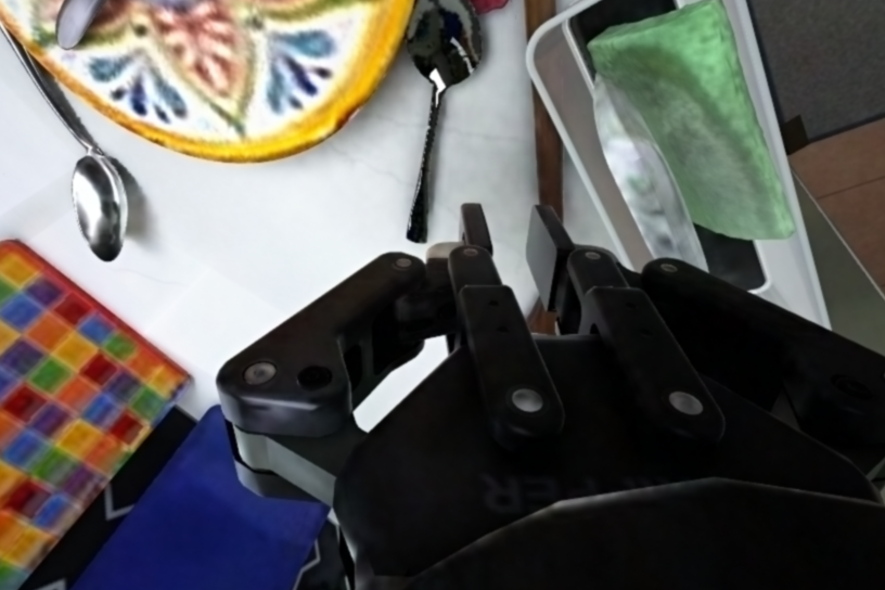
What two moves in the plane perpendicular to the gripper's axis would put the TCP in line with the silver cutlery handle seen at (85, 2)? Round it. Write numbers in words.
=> Left: twenty-one centimetres, up: seven centimetres
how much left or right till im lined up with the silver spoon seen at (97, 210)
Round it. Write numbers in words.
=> Left: twenty-nine centimetres
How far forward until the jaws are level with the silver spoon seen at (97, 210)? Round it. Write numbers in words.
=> Nineteen centimetres
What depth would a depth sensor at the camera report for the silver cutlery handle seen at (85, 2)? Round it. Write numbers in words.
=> Twenty-five centimetres
